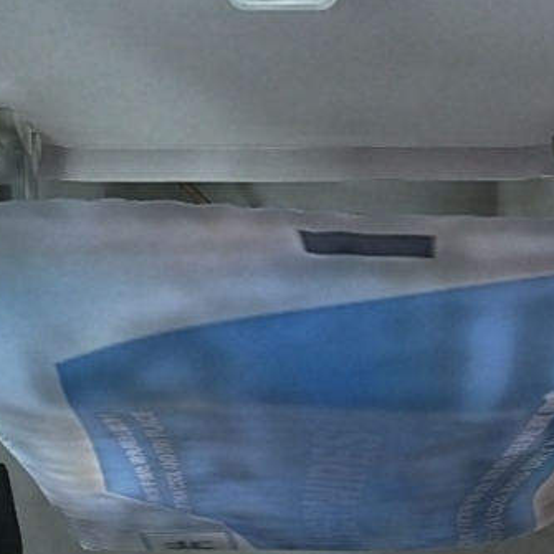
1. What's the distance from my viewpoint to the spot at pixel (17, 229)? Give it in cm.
8
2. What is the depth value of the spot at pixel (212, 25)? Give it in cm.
15
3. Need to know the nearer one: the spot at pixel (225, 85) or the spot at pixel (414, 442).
spot at pixel (414, 442)
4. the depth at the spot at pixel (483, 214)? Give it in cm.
35
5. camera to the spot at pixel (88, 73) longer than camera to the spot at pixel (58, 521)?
no
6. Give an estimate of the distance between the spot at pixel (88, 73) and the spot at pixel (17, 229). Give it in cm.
10
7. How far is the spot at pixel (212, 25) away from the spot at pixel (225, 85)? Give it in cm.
3
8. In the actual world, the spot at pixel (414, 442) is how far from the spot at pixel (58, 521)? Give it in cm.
19
